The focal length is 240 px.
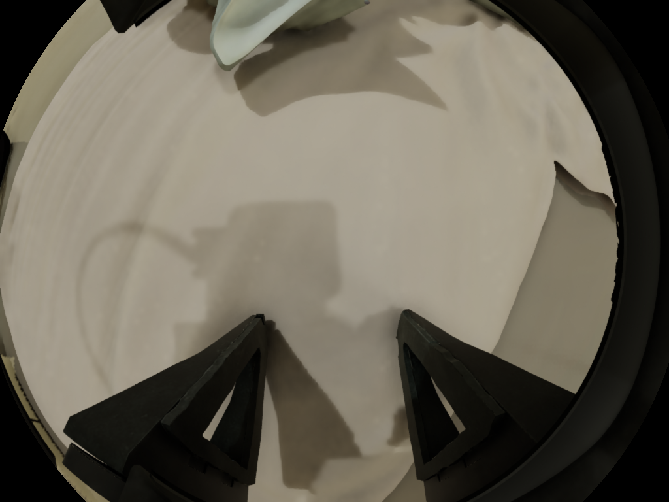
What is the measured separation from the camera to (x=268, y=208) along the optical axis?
10.2 centimetres

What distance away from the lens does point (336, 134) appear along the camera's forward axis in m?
0.106

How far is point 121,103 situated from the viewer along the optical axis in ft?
0.343

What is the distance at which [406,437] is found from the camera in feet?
0.314

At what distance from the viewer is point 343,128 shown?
10.6cm

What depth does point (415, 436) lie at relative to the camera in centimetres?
6.5

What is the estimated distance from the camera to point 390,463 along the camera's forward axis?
0.317 ft

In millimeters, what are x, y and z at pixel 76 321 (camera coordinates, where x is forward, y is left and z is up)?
(93, 177, -49)

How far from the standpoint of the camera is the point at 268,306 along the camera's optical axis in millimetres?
100

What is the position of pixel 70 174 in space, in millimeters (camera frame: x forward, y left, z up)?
(100, 203, 59)

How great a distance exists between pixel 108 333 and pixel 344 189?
0.163m

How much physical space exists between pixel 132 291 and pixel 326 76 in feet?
0.515

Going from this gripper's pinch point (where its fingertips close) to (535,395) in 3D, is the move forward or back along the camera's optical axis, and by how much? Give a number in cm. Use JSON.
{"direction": "back", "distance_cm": 6.5}

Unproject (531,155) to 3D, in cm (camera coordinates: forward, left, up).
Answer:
(10.8, -12.2, 5.9)

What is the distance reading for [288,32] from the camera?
11.3 cm

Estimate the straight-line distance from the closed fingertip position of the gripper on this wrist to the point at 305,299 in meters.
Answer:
0.016

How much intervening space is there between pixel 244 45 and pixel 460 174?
128 mm

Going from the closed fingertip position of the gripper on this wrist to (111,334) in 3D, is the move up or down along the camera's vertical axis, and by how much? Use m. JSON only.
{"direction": "down", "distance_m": 0.020}

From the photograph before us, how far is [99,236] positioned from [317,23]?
185 mm

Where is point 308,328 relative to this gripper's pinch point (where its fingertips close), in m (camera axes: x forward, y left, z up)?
(0.003, 0.010, -0.002)

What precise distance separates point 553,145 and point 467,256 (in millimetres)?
119

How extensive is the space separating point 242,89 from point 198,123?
0.030 m
